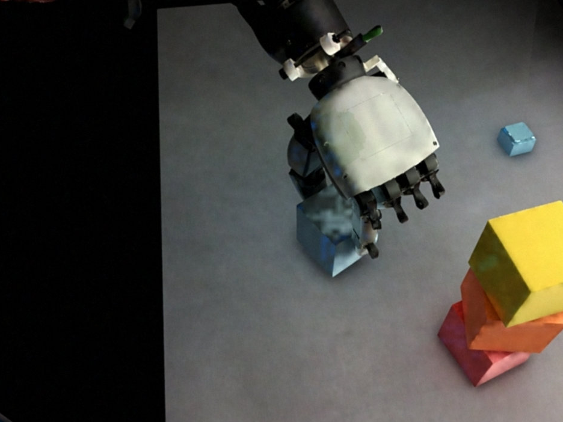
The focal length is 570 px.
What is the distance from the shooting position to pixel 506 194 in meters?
0.639

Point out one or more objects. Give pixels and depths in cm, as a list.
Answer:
- orange cube block [485, 329]: 43.3 cm
- small blue block [515, 145]: 65.9 cm
- red cube block [489, 363]: 46.5 cm
- large yellow cube block [526, 245]: 38.6 cm

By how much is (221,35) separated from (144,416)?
2.172 ft

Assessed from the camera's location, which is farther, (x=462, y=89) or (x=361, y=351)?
(x=462, y=89)

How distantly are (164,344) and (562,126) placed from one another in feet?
1.779

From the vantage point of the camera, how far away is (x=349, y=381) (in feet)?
1.687

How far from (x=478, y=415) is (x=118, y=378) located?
737 mm

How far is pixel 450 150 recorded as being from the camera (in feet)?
2.239

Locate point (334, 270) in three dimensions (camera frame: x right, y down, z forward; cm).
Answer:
(5.2, 5.9, 55.8)

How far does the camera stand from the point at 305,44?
1.492 ft

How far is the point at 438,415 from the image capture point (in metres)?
0.493

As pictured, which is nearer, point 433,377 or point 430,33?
point 433,377

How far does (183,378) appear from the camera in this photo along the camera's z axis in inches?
20.52

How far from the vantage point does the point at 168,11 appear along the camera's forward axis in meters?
0.872

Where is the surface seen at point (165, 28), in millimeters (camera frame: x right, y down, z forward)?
(-172, -272, 847)

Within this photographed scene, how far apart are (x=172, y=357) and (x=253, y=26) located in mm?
309

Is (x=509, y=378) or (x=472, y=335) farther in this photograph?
(x=509, y=378)

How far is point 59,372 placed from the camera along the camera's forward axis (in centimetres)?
105.7
